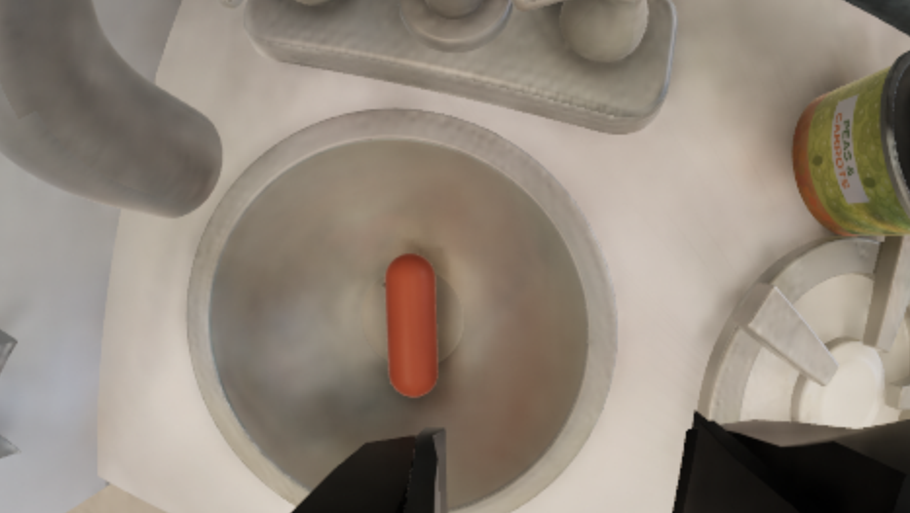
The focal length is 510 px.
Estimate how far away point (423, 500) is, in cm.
5.0
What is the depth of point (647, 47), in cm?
16.4
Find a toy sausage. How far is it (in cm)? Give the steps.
Pixel: (417, 330)
Edges: (409, 253), (413, 397)
Span in pixels = sqrt((413 - 409)**2 + (397 - 253)**2) = 144 px
Real span ~ 6.2 cm
Distance from the camera = focal length * real span / span in pixels = 510 * 6.2 / 144 = 22.0 cm
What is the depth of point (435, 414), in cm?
22.2
